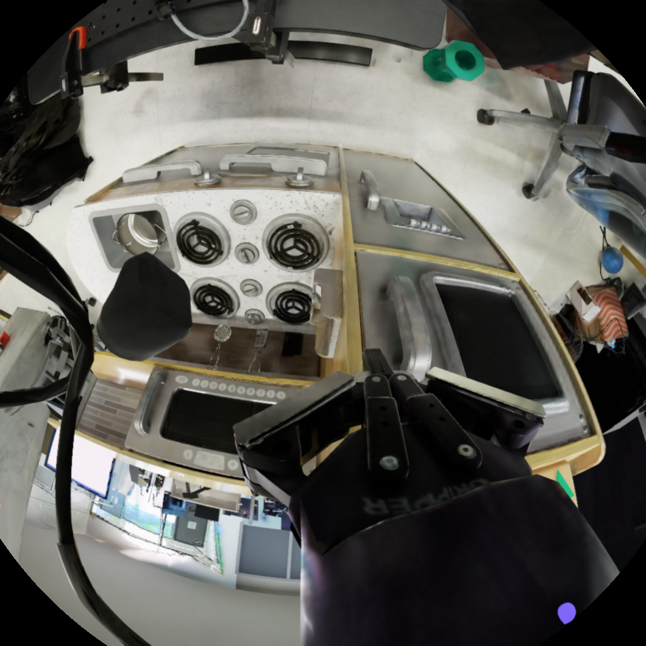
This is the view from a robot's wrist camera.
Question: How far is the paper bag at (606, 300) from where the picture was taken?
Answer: about 102.1 cm

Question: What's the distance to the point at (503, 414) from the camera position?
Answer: about 8.7 cm

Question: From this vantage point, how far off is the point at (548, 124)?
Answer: about 51.2 cm

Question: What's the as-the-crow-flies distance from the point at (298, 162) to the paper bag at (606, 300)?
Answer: about 196.0 cm

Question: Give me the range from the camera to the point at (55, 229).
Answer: about 99.3 cm

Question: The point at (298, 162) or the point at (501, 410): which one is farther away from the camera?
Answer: the point at (298, 162)

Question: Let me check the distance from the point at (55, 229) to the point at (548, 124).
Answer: about 251.1 cm

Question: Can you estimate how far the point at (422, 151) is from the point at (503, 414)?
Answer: about 102.7 cm

